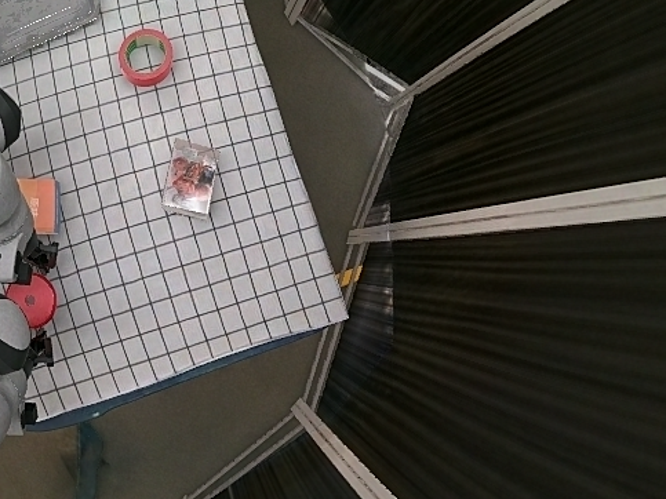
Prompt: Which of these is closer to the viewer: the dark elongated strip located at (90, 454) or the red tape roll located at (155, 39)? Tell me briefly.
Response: Should be the red tape roll.

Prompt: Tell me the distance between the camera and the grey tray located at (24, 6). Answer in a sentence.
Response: The depth is 83.0 cm.

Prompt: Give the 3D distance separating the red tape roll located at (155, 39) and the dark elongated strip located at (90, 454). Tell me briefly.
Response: ~131.1 cm

